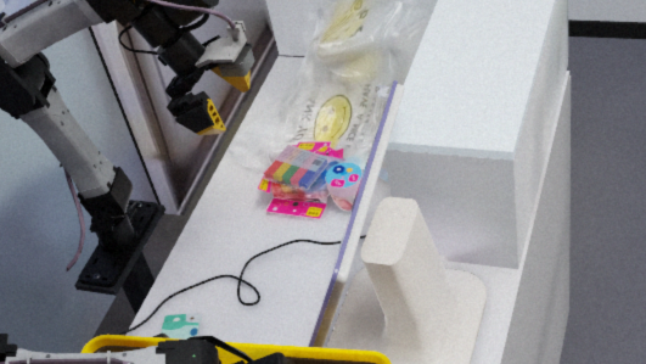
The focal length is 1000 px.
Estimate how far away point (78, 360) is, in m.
1.120
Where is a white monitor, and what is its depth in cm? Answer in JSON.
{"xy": [413, 294], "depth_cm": 138.6}
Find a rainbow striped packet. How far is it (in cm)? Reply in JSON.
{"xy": [301, 162], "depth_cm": 175.7}
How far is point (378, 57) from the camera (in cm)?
185.3
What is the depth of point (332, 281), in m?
1.203
